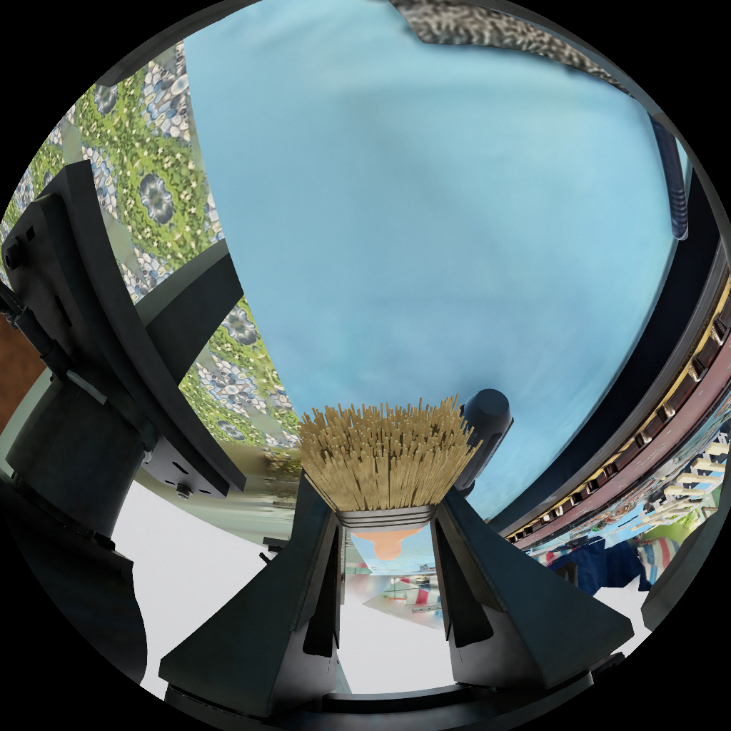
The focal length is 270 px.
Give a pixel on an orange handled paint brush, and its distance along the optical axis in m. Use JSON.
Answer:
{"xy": [374, 482], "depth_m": 0.054}

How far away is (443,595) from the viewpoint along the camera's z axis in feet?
0.209

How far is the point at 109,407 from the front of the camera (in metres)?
0.075

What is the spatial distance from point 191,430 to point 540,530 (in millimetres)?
314

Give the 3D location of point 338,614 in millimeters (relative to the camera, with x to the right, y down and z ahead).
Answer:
(-9, 83, 63)

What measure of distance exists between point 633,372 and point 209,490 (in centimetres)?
24.5

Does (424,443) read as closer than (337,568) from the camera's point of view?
Yes

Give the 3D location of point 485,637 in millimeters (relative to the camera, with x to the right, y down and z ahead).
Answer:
(38, 87, 48)

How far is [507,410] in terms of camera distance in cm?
8.0

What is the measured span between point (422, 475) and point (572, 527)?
507 mm

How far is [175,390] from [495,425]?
137mm

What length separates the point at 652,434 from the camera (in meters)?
0.129

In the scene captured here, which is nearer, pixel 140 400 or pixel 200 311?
pixel 140 400

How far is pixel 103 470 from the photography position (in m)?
0.065

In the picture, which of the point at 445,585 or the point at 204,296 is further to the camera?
the point at 204,296

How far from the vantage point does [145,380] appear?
9.1cm

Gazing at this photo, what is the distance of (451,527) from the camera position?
61 millimetres

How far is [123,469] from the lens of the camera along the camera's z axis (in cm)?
7.6
